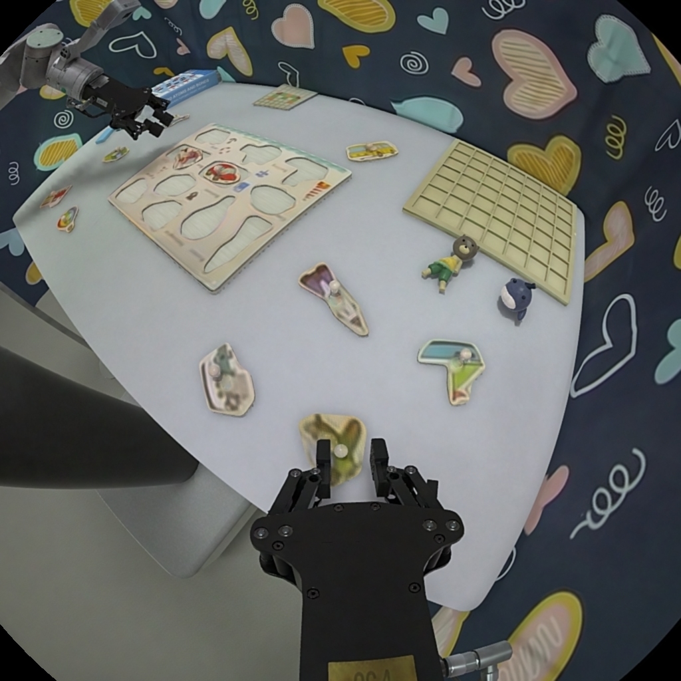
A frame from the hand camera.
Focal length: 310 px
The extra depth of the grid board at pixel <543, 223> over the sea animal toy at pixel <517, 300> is 7.3 centimeters.
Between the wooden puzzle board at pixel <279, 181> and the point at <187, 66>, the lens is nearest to the wooden puzzle board at pixel <279, 181>.
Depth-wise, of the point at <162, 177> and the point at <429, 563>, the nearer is the point at <429, 563>.
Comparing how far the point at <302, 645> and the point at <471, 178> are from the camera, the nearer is the point at <302, 645>.
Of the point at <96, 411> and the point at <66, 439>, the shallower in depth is the point at <66, 439>.
